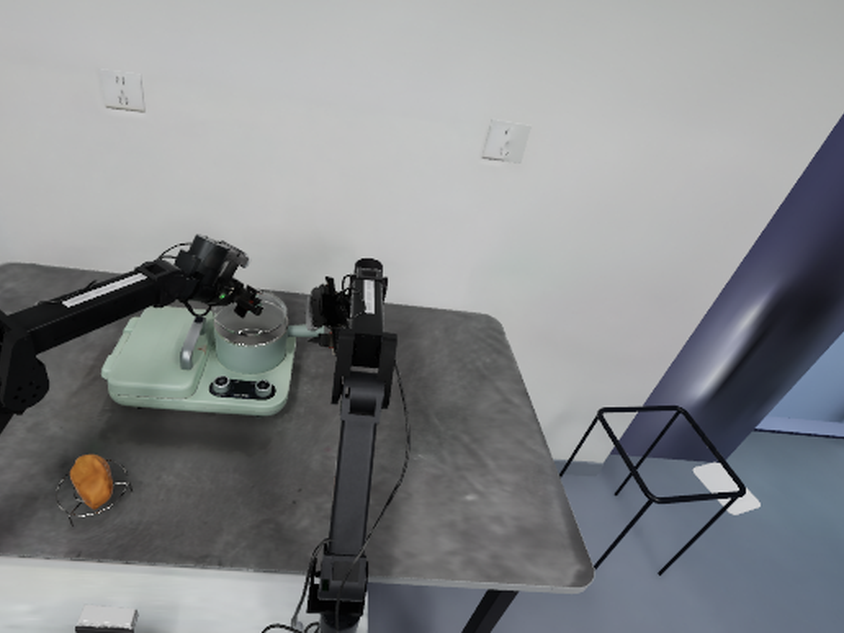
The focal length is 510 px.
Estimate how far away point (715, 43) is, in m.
1.102
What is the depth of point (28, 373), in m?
0.673
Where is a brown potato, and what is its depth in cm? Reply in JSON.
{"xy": [85, 480], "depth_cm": 84.4}
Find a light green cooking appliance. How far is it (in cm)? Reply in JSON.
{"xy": [172, 365], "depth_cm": 105.1}
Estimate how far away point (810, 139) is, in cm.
124.0
